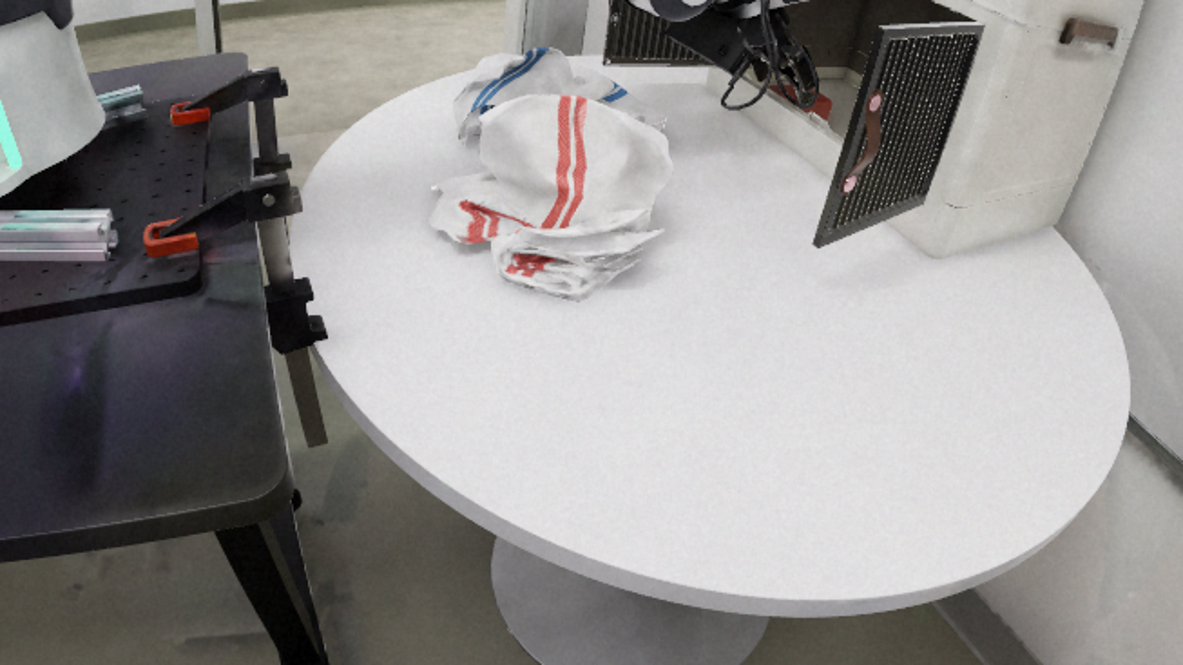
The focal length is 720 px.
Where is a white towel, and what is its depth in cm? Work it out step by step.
Location: (569, 194)
Endpoints: (502, 278), (614, 109)
Span in pixels = sqrt((614 - 502)^2 + (278 - 109)^2) = 203 px
Real span: about 16.9 cm
Depth = focal length * real span / span in pixels = 720 * 16.9 / 203 = 59.9 cm
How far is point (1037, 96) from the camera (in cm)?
64.9
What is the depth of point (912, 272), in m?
0.69
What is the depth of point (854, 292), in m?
0.65
